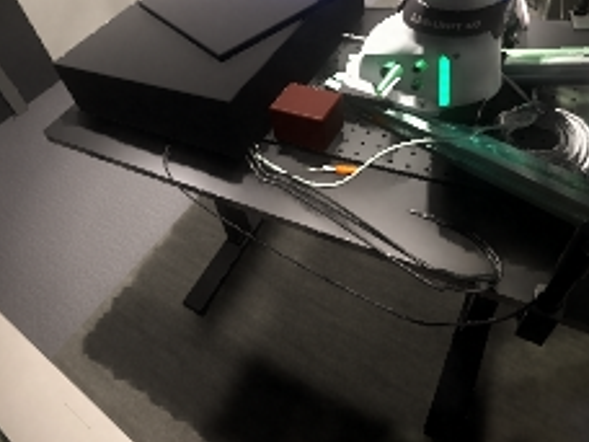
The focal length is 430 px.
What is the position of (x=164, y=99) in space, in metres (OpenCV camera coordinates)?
(-0.219, -0.200, 0.670)

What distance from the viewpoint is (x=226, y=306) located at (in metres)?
1.40

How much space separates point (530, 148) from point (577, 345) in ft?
2.66

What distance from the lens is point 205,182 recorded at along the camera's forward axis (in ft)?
2.26

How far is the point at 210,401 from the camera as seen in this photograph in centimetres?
122.6

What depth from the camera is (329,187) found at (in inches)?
25.73

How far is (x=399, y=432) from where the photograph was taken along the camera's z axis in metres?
1.15

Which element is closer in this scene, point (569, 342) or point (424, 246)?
point (424, 246)

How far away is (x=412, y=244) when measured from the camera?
1.922ft

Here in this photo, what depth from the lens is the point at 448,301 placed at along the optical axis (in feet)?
4.42

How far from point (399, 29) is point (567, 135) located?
26.8 centimetres

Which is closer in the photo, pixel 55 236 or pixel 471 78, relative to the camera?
pixel 471 78

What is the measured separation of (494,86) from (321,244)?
923 mm

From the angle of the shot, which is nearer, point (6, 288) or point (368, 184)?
point (368, 184)

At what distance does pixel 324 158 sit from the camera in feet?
2.28

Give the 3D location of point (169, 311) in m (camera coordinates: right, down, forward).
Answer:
(-0.427, 0.290, 1.407)

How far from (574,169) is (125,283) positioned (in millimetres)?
1335
